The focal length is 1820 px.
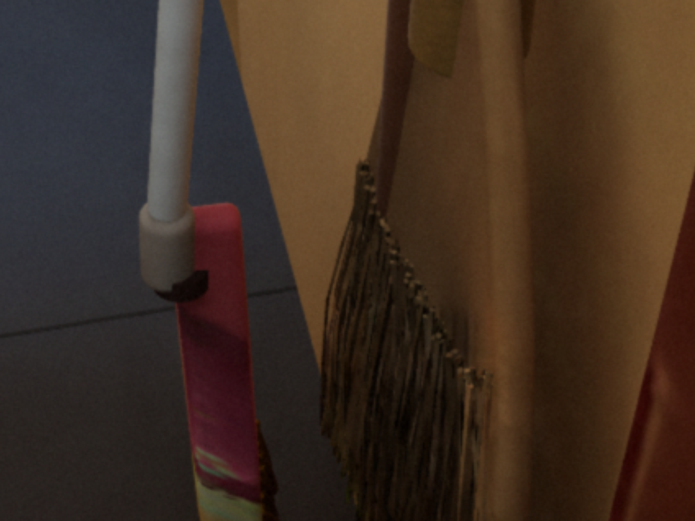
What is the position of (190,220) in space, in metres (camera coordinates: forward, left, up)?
(0.862, 0.074, 0.019)

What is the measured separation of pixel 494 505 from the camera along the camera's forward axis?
0.614 metres

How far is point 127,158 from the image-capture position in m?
1.587

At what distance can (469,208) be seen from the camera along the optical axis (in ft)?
1.935

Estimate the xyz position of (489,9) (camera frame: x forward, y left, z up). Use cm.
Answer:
(55.4, -4.2, 7.4)

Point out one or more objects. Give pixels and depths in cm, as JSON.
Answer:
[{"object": "brown broom", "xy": [454, 200], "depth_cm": 60.6}, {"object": "pink brush", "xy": [182, 249], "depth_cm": 86.6}]

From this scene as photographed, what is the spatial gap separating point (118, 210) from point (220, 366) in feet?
2.090

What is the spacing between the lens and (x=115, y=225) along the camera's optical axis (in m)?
1.532

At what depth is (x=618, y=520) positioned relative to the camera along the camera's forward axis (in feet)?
1.627

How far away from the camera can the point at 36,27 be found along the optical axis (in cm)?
170.7

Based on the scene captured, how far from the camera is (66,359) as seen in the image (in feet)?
4.695

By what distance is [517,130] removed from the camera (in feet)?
1.837
